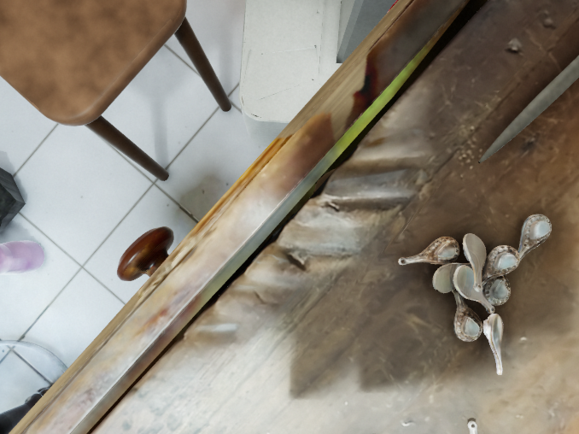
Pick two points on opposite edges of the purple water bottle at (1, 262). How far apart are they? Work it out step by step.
Actual span: about 7.4 cm
Edge pixels: (1, 243), (2, 274)
Apparent span = sqrt((2 - 1)^2 + (274 - 243)^2) = 31 px
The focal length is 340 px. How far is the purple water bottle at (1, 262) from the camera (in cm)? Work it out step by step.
Distance from the camera = focal length * actual span / apparent span = 340 * 7.4 / 31 = 81.2 cm
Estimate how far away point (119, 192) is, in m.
0.936
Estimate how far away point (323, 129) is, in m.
0.174
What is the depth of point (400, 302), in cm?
13.2
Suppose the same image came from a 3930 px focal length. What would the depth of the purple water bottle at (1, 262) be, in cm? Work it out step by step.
Distance from the camera = focal length * actual span / apparent span = 3930 * 7.4 / 31 = 938.1 cm
